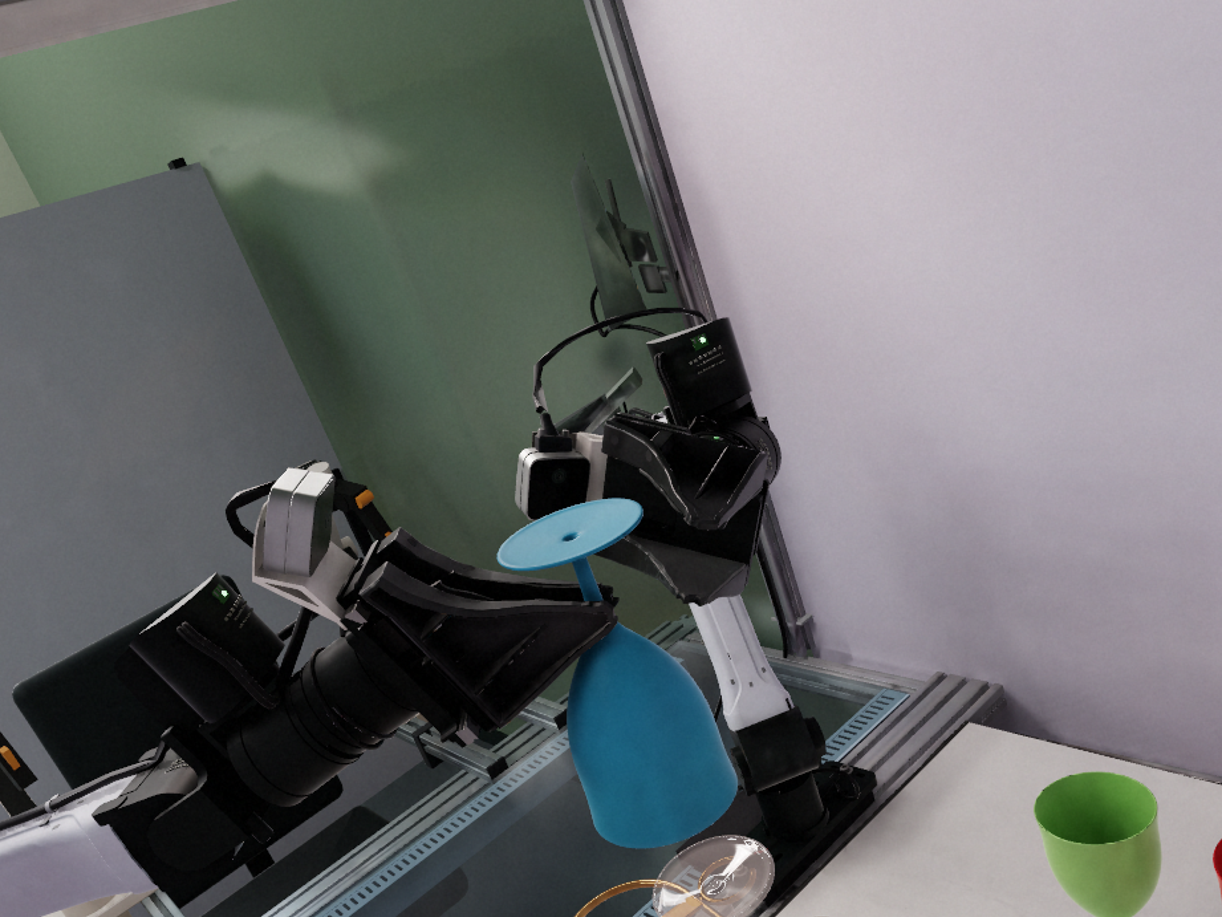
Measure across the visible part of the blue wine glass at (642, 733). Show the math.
Real size ≈ 7.7 cm
Endpoints: (573, 761), (709, 707)
Size in the image = √((709 − 573)² + (761 − 707)²) = 146 px
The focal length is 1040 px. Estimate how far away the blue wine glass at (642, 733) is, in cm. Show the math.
Depth = focal length × real size ÷ size in the image = 1040 × 7.7 ÷ 146 = 54.8 cm
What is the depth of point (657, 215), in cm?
122.1
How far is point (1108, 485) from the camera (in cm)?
99.1
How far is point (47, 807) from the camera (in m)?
0.600
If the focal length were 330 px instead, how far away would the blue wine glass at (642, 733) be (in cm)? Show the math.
Depth = focal length × real size ÷ size in the image = 330 × 7.7 ÷ 146 = 17.4 cm
